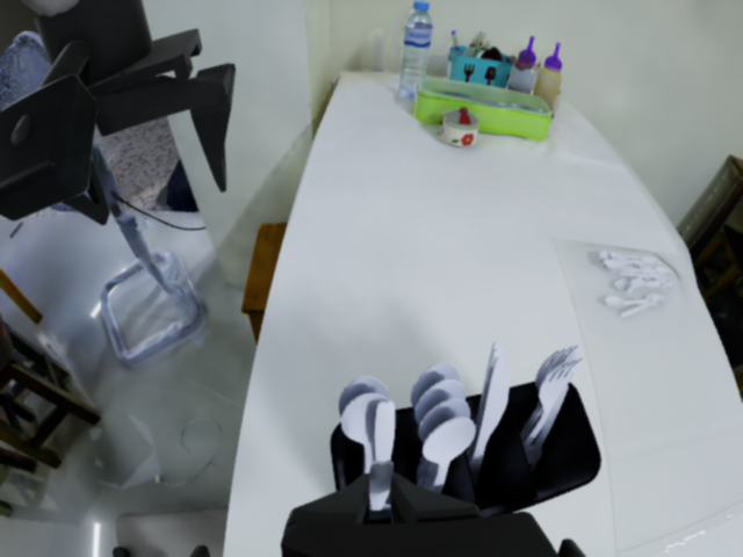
**What is the current distance between the fingertips and the white forks at <553, 388>, in centimeters? Just the number.**
14.4

**Which way is the clear plastic bag at <641, 377> from the fingertips, left or right, and how far, in centimeters? Just the number. Count right as positive.**
34.1

**how far left or right do the fingers have to go to be in line with the white knives at <492, 406>
[centimeters] Just the number. Count right as positive.**
7.7

